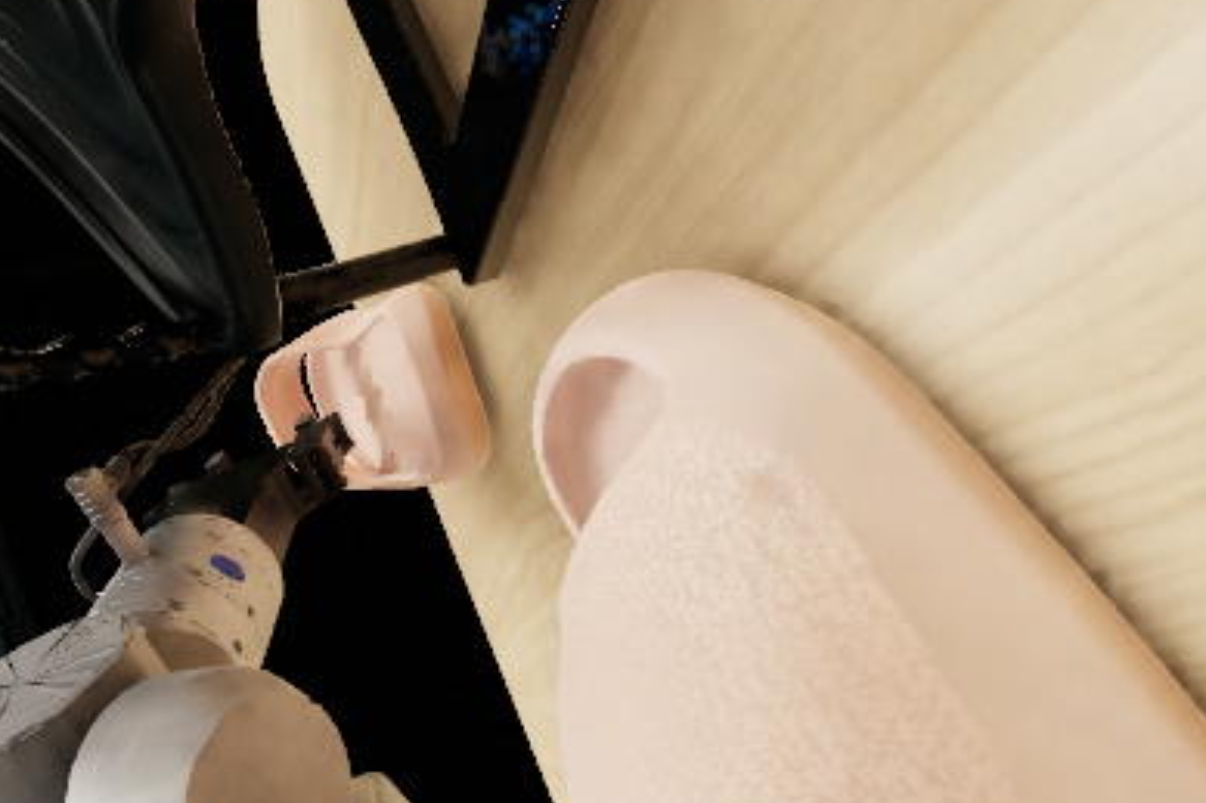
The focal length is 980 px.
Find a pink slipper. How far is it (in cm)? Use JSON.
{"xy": [426, 385], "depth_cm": 41.1}
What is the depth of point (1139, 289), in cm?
13.2
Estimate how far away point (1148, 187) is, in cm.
12.6
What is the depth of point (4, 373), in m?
0.306
